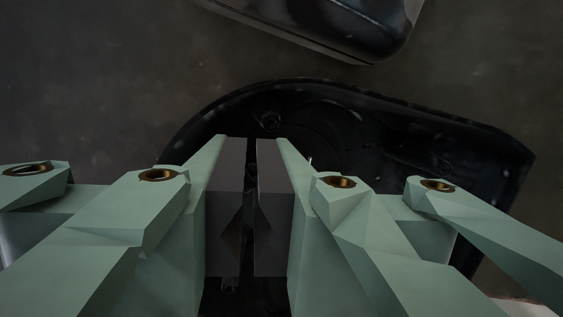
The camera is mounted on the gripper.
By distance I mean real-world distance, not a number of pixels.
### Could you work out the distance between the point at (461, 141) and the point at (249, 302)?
6.6 inches

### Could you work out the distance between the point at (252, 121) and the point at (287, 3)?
3.4 inches

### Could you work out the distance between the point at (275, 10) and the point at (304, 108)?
3.1 inches

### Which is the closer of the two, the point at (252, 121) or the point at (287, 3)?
The point at (287, 3)

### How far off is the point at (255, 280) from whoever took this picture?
7.3 inches

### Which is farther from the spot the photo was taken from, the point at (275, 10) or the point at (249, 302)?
The point at (249, 302)

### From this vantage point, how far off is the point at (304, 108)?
7.0 inches

